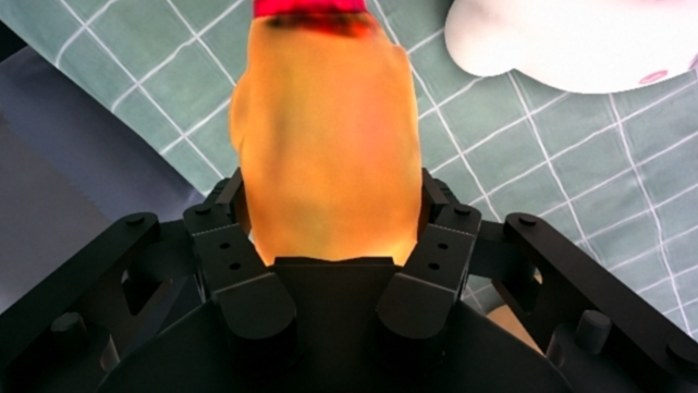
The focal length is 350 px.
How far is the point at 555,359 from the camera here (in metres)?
0.078

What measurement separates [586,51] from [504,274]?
0.462 ft

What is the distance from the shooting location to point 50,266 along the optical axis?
30.1 cm

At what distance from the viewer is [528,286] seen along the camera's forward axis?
11.1cm

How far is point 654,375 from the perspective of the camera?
0.214 feet

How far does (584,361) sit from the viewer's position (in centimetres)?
7.3

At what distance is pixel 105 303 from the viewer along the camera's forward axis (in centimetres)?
8.1

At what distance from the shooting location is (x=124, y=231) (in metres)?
0.096

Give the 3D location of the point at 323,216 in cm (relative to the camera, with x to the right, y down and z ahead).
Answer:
(-0.8, 0.6, 10.8)

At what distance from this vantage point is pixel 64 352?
0.068 metres

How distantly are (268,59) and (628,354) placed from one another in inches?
4.47

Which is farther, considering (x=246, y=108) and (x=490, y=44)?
(x=490, y=44)

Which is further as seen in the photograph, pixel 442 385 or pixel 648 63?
pixel 648 63

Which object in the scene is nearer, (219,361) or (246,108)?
(219,361)

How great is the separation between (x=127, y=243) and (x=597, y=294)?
0.115 meters

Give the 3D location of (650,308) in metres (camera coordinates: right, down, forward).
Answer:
(0.063, 0.023, 0.077)

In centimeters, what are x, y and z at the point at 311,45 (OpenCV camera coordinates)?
(-1.2, -4.6, 10.3)

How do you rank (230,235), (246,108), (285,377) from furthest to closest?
1. (246,108)
2. (230,235)
3. (285,377)

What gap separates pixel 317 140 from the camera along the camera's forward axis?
10.5 cm

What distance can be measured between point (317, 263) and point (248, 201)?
0.166 ft

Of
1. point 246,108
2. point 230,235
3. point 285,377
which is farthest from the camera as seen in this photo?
point 246,108

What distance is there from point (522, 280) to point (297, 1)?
0.109 metres
